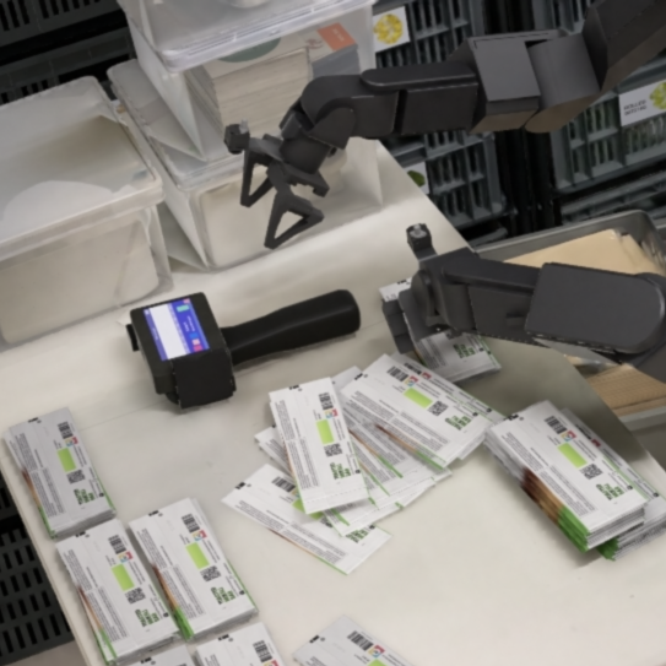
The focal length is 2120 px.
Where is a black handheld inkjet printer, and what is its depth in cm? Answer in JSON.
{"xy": [190, 326], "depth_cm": 265.2}
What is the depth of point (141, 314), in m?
2.680
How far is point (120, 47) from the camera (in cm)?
318.2
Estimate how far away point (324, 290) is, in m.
2.781
